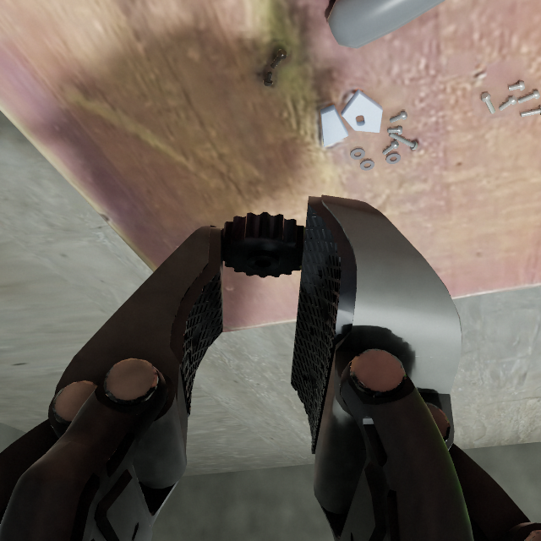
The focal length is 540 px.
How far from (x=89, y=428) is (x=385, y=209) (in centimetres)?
29.9

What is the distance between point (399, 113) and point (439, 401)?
221 mm

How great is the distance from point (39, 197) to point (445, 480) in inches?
57.96

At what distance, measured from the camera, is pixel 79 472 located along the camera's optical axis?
6.7 centimetres

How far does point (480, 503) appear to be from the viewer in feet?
0.28

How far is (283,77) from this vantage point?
261mm

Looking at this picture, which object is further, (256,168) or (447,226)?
(447,226)

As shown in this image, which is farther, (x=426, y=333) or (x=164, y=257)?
(x=164, y=257)

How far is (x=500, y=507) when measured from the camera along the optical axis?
0.08m

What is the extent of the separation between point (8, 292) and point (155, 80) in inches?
68.24

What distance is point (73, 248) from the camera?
158.5 cm

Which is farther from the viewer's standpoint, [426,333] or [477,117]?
[477,117]

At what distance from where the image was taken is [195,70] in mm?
257

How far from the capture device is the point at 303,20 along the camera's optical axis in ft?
0.78

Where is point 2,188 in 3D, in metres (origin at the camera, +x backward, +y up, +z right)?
(-1.355, 0.205, -0.668)

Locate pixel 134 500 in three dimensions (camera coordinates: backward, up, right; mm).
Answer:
(-81, -34, -20)

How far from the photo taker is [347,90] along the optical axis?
269 mm
